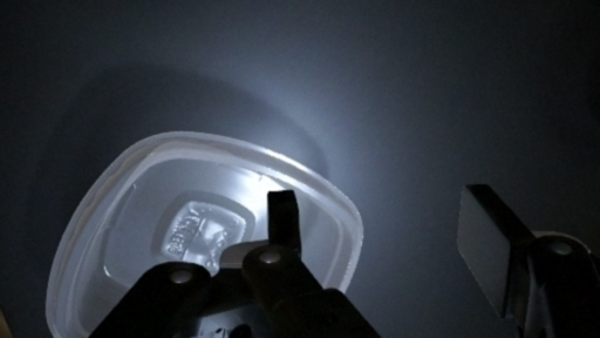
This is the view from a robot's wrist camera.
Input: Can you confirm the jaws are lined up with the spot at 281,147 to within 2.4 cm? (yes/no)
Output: No
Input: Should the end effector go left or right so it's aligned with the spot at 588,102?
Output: Right
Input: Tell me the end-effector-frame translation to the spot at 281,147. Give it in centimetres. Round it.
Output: Left by 2 cm, down by 5 cm and forward by 21 cm
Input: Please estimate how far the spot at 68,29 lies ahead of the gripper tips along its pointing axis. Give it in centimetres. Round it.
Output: 18 cm
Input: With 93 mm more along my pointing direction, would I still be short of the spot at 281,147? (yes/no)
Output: Yes
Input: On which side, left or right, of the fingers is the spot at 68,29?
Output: Left
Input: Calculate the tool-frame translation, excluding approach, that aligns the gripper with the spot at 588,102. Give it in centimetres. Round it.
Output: Right by 21 cm and down by 3 cm
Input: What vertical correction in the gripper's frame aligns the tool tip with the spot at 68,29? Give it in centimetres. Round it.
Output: Up by 3 cm
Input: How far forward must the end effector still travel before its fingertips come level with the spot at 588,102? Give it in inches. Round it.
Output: 10 in
